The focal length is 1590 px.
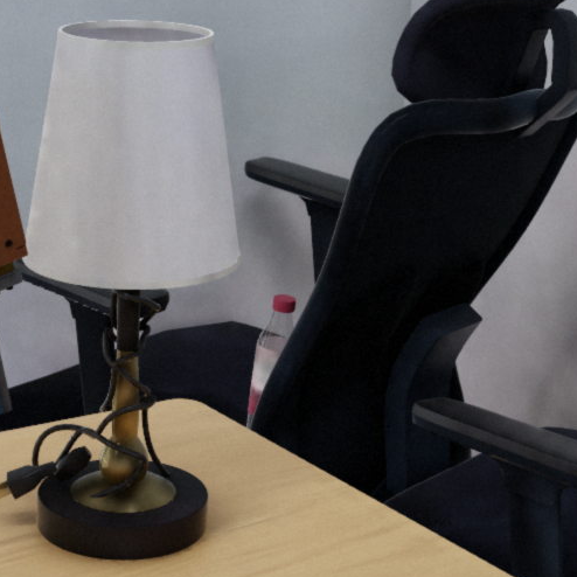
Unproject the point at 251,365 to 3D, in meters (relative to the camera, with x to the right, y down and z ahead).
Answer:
(-0.057, 0.117, 2.452)

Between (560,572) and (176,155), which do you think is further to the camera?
(560,572)

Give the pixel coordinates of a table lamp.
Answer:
[154, 125]

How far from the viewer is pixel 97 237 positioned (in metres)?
1.09

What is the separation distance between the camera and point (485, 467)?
7.025 feet

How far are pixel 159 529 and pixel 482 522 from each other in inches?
34.21

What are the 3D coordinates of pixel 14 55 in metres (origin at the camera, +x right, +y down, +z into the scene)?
(-0.399, -0.339, 2.287)

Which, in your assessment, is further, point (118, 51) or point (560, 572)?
point (560, 572)

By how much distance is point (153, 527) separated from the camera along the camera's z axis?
3.836 feet

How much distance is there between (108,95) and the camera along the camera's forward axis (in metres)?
1.08

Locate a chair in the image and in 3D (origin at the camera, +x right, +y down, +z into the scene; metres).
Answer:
(478,176), at (0.237, -0.140, 1.991)

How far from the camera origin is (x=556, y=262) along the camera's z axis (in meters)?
2.53

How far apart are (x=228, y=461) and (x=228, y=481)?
0.140 feet

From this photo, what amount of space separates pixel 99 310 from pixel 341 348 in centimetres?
30.6

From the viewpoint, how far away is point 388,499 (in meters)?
2.09

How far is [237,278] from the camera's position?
2.64m

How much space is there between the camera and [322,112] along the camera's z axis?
2661 millimetres

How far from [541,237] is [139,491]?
4.786 feet
